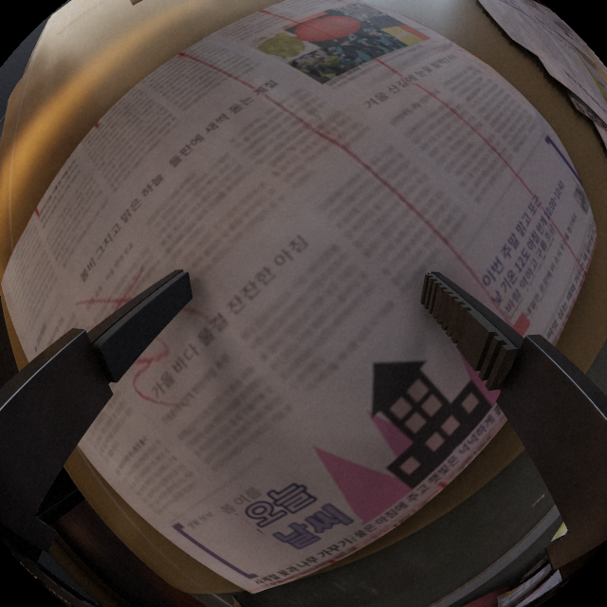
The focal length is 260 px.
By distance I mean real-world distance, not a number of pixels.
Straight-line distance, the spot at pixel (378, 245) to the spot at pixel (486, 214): 6.2 cm.
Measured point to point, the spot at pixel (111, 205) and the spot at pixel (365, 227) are 13.5 cm apart.
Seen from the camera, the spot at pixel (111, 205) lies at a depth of 11.3 cm.
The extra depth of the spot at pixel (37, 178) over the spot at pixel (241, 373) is 2.1 cm.
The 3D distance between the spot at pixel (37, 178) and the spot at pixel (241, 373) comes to 23.9 cm.
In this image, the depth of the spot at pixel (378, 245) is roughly 10.5 cm.
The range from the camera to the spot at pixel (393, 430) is 10.0 cm.
